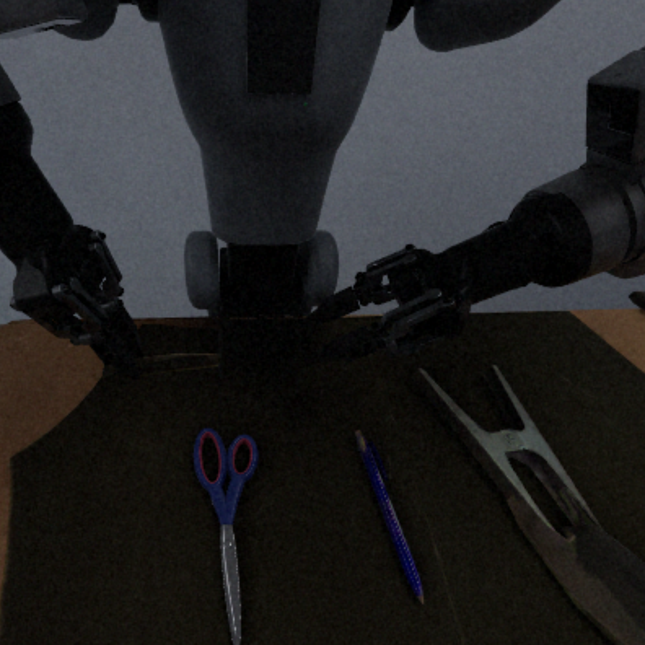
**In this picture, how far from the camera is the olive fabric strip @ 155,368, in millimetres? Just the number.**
266

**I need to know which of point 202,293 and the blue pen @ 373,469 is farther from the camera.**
point 202,293

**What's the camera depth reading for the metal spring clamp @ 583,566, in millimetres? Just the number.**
293

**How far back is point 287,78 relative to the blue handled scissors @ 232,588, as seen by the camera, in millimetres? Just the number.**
168

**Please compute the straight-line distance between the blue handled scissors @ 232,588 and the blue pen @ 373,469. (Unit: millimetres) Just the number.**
168

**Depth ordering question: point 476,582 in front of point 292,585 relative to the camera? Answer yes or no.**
No

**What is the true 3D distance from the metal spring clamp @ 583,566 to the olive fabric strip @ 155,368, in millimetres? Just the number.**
397

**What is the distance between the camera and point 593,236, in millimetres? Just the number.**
257

